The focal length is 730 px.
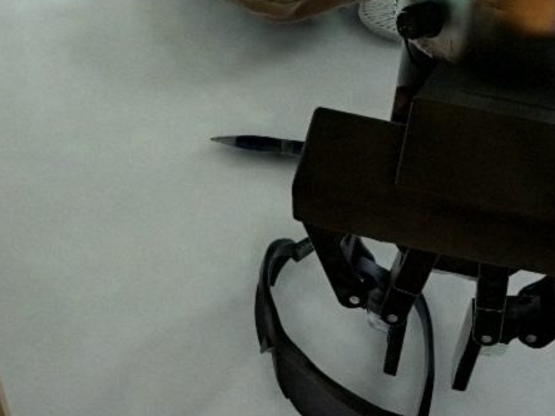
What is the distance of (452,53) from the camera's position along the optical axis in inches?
8.63

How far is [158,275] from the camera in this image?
1.425ft

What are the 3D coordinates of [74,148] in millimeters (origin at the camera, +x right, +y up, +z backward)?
(-143, 42, -522)

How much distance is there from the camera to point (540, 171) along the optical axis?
18.3 cm

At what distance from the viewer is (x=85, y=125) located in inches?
21.37

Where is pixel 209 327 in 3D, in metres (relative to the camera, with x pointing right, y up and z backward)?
(-0.037, -0.066, -0.406)

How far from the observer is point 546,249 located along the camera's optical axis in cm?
18.0

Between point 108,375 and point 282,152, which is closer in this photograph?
point 108,375

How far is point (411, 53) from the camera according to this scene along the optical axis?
0.250 metres

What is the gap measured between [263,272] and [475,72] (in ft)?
0.630

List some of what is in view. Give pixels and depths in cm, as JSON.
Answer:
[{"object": "black sunglasses", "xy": [331, 401], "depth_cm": 33.5}, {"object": "blue pen", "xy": [262, 143], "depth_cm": 52.0}]

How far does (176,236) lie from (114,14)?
303 millimetres

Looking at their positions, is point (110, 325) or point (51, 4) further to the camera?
point (51, 4)

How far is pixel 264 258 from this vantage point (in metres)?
0.392

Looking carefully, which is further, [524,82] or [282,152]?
[282,152]

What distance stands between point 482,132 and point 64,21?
1.804 ft

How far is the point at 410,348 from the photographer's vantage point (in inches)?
15.80
